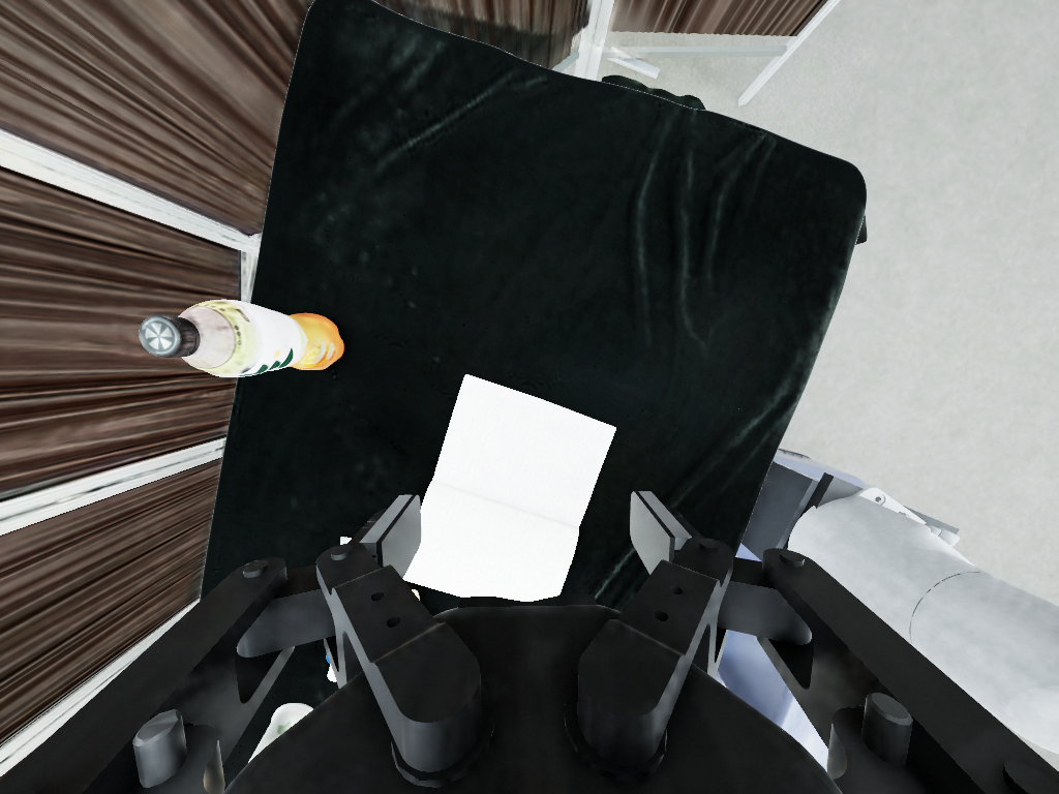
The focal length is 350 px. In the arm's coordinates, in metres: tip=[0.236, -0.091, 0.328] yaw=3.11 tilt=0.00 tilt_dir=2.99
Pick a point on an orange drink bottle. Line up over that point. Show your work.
Orange drink bottle: pixel (269, 336)
Spot straight below the gripper: (523, 400)
Offset right in the image ≈ -0.226 m
Offset up in the image ≈ 0.079 m
Image right, in the arm's axes = (cos(yaw), sin(yaw)) = (cos(3.11), sin(3.11)) = (-1.000, 0.032)
Image up, in the arm's axes = (-sin(yaw), cos(yaw)) = (-0.032, -1.000)
Move = offset right × image right + offset up × image up = -0.226 × (-1.000, 0.032) + 0.079 × (-0.032, -1.000) = (0.223, -0.086) m
Goal = tip + move = (0.236, -0.091) + (0.223, -0.086) = (0.459, -0.177) m
Distance to move = √(0.223² + (-0.086)²) = 0.239 m
Lined up before moving (within 0.02 m)? 0.239 ≥ 0.02, so no
